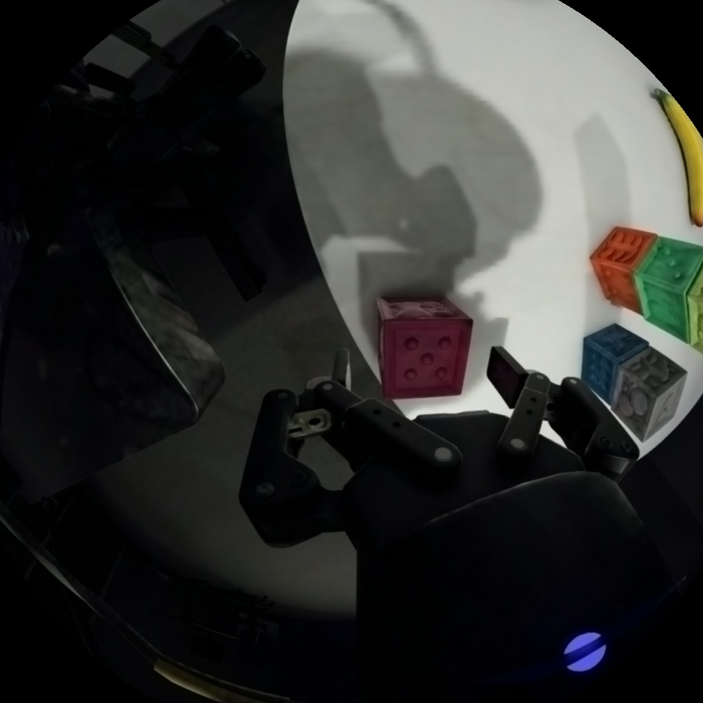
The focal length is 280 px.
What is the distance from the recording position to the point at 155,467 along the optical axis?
55.33 inches

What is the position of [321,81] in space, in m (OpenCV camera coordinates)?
(-0.023, -0.189, 0.130)

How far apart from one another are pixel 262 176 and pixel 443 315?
883 millimetres

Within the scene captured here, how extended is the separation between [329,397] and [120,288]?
0.110 meters

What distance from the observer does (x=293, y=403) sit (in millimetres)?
105

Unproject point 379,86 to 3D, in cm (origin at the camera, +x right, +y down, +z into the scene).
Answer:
(1.8, -18.5, 13.1)

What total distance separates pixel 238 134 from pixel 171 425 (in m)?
0.992

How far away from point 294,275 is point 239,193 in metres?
0.353

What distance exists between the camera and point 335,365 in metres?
0.135

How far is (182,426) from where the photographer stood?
12.8cm

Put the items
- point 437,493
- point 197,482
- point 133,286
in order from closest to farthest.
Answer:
point 437,493, point 133,286, point 197,482

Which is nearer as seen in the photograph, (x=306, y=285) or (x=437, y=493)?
(x=437, y=493)

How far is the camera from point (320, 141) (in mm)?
152

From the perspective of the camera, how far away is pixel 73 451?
0.506ft

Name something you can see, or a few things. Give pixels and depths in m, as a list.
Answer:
- dark blue block (600,360): 0.188 m
- magenta block (417,361): 0.167 m
- orange block (623,292): 0.159 m
- grey block (636,399): 0.141 m

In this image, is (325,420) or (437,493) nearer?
(437,493)

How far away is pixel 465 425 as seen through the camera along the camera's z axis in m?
0.090

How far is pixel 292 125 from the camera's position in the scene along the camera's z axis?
146 millimetres
